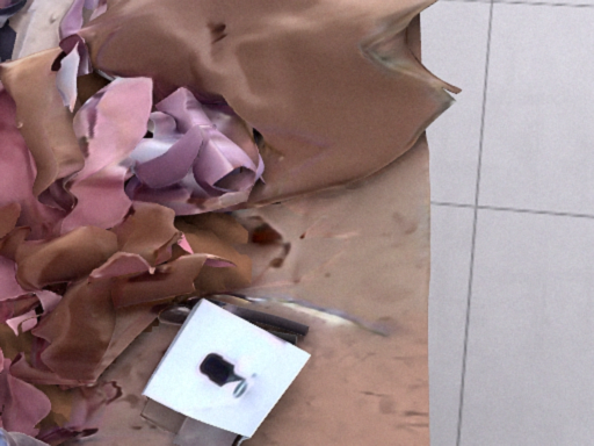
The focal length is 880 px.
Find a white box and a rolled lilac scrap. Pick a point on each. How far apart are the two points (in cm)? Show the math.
White box: pixel (226, 369), depth ≈ 86.6 cm
Rolled lilac scrap: pixel (197, 134), depth ≈ 96.6 cm
Difference in the image plane ≈ 24.6 cm
Depth difference = 96.6 - 86.6 = 10.0 cm
Distance = √(difference in the image plane² + depth difference²) = √(24.6² + 10.0²) = 26.6 cm
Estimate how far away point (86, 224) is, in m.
0.952
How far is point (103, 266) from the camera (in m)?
0.898
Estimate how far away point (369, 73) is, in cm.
100.2
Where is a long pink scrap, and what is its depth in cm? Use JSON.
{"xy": [114, 135], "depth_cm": 98.5}
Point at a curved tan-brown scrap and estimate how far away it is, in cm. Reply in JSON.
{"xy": [56, 131], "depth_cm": 95.1}
